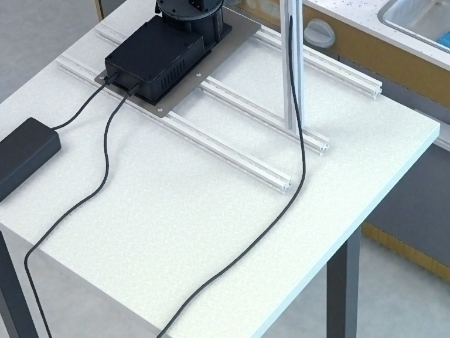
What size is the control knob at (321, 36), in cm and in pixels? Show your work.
Actual span ≈ 5.3 cm
Opposite edges: (307, 26), (332, 43)
Apparent span = √((332 − 307)² + (43 − 26)²) = 30 px
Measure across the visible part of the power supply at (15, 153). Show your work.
Actual span ≈ 6.3 cm
Opposite edges: (3, 139), (33, 173)
Apparent span = √((33 − 3)² + (173 − 139)²) = 45 px
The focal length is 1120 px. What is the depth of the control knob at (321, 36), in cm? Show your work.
Depth = focal length × actual span ÷ apparent span = 1120 × 5.3 ÷ 30 = 197.9 cm
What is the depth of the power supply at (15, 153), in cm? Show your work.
Depth = focal length × actual span ÷ apparent span = 1120 × 6.3 ÷ 45 = 156.8 cm
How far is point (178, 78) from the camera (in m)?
1.611
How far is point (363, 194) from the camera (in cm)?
148.4
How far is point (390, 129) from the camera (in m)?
1.556
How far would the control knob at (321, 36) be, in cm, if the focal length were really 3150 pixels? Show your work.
Depth = focal length × actual span ÷ apparent span = 3150 × 5.3 ÷ 30 = 556.5 cm
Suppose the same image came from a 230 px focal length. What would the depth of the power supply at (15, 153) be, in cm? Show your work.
Depth = focal length × actual span ÷ apparent span = 230 × 6.3 ÷ 45 = 32.2 cm
